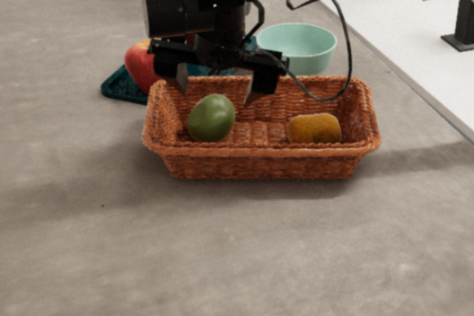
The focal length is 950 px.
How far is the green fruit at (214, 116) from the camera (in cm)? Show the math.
Real span ≈ 7.2 cm
Endpoints: (193, 138), (230, 101)
Span in the image = √((230 − 193)² + (138 − 101)²) = 52 px
Depth = focal length × real span / span in the image = 950 × 7.2 / 52 = 131.5 cm
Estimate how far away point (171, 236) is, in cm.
110.3
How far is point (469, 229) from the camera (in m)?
1.130
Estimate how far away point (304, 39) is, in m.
1.485
